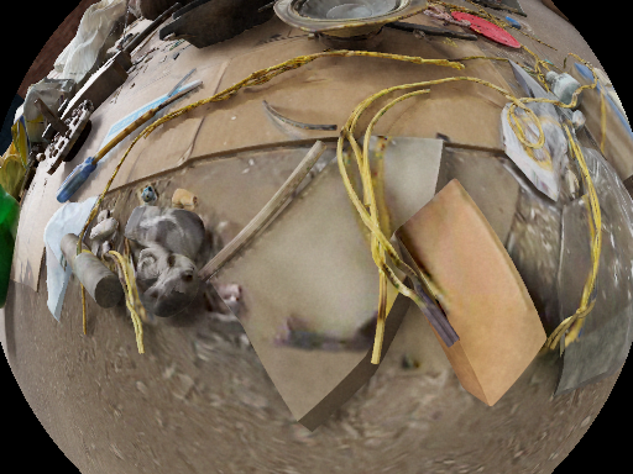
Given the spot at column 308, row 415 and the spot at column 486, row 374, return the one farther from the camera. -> spot at column 308, row 415
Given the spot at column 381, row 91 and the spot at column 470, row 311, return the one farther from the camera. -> spot at column 381, row 91
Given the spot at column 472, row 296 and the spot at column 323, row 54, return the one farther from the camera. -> spot at column 323, row 54
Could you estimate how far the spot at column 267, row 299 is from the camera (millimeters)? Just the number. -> 108
